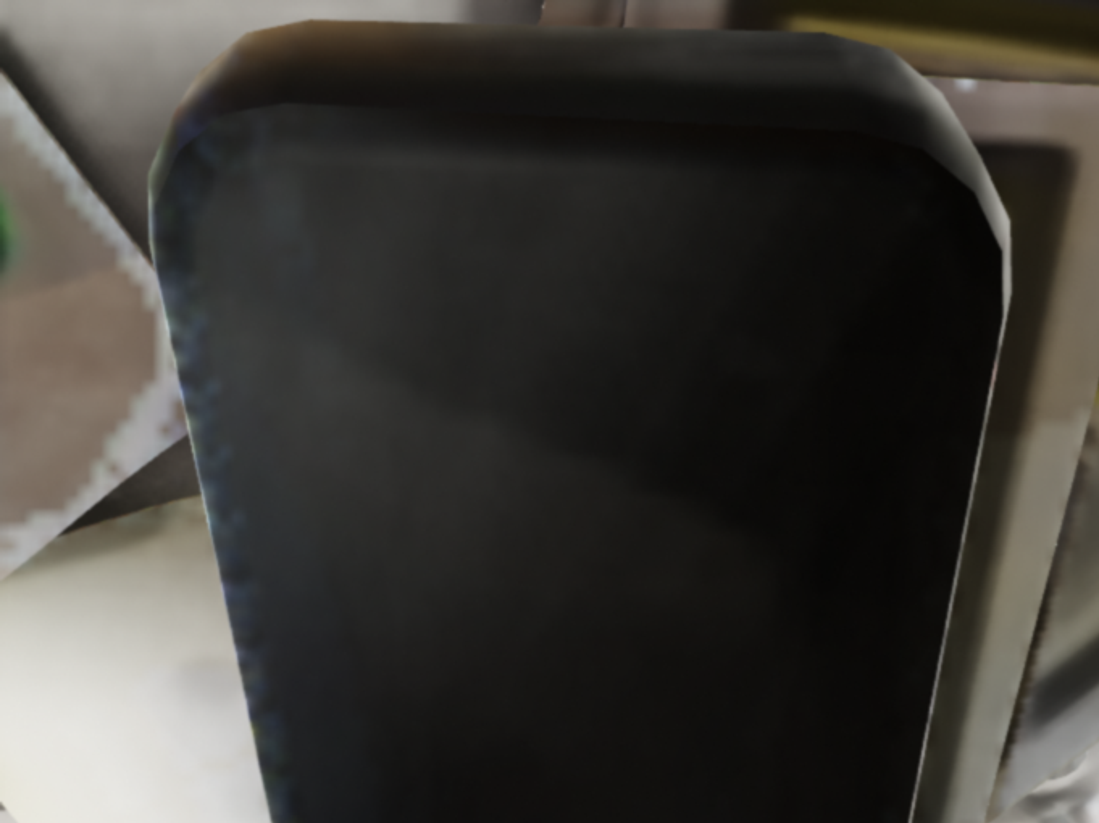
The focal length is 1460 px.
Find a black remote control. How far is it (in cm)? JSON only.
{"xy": [589, 313], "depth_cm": 6.0}
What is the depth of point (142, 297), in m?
0.136
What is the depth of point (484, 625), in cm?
7.1
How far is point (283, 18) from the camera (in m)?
0.124
